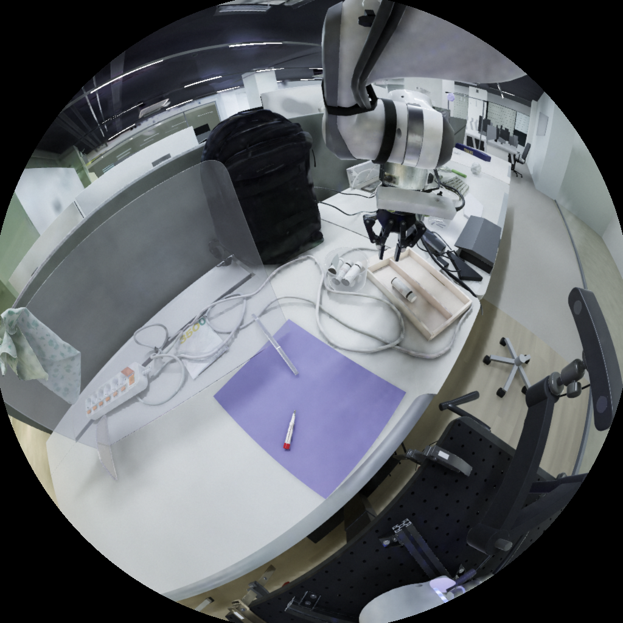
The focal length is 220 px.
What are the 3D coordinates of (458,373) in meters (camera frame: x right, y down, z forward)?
(0.852, 0.358, 1.052)

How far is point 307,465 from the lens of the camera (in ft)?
1.107

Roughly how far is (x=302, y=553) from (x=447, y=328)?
118.5 cm

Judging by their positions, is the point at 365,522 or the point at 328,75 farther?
the point at 365,522

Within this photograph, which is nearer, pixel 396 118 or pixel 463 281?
pixel 396 118

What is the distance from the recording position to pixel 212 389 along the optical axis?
452 millimetres

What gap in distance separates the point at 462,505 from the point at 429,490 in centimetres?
8.2

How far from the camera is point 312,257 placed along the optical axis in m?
0.660

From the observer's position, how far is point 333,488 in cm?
30.5

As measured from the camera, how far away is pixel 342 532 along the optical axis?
66.0 cm

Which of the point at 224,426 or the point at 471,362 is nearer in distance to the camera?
the point at 224,426

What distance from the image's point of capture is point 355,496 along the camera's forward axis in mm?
678

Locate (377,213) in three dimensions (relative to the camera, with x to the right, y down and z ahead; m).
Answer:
(0.131, -0.195, 0.395)

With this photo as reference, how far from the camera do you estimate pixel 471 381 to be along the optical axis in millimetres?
1006

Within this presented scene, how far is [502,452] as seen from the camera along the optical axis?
24.5 centimetres

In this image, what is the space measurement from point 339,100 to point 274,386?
18.73 inches

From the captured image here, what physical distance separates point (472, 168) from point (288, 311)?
174.1 centimetres

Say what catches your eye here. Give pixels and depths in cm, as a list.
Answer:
- dark grey box [482, 245]: 55.6 cm
- clear acrylic partition [171, 320]: 31.6 cm
- purple paper sheet [330, 414]: 39.3 cm
